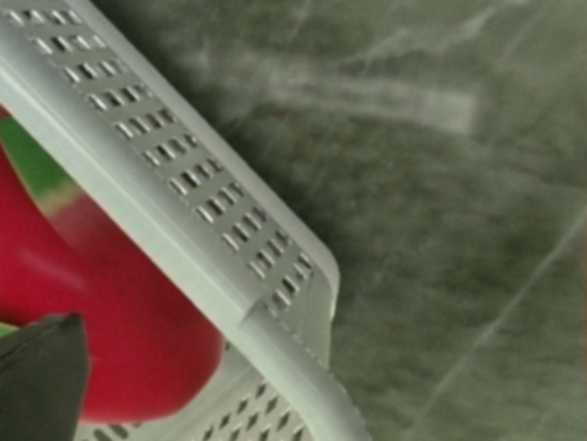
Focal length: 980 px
Give me the range from the camera to the white plastic basket @ 41,82. Round it. Spell it out.
Answer:
twenty-one centimetres
In terms of depth, which comes first from the camera: the point at 446,279 or the point at 2,197?
Answer:
the point at 2,197
The point at 534,353 and the point at 70,383: which one is nearer to the camera?
Answer:
the point at 70,383
Which is nearer to the camera, would you say: the point at 353,359 or the point at 112,381?
Answer:
the point at 112,381
Along the viewing direction, how far away is the point at 169,0? Round it. Spell it out.
Answer:
thirty-two centimetres
